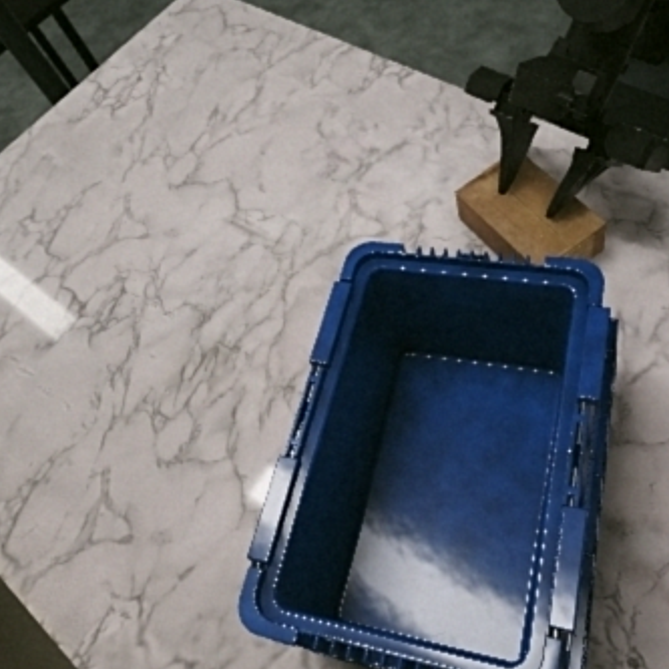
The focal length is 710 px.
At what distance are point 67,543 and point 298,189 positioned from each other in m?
0.434

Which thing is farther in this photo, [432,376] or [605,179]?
[605,179]

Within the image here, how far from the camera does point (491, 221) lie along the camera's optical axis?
26.17 inches

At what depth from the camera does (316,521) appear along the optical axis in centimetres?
50.8

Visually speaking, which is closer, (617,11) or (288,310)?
(617,11)

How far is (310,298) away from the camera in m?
0.730

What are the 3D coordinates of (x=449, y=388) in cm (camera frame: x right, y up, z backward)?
(10.4, -4.9, -63.4)

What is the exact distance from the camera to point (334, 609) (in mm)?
564

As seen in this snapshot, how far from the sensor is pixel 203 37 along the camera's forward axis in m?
0.988

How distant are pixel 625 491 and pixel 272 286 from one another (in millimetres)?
399

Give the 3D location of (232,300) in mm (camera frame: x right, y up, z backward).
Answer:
(-107, 36, -754)

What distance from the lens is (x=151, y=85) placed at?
3.161 feet

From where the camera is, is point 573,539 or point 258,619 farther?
point 258,619

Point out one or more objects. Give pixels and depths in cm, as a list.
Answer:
- blue storage crate (382, 493): 60.3 cm

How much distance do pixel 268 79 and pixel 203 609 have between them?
640mm

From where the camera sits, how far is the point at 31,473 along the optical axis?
28.04 inches

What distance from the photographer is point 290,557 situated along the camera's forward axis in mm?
471

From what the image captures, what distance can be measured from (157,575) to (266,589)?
20.7cm
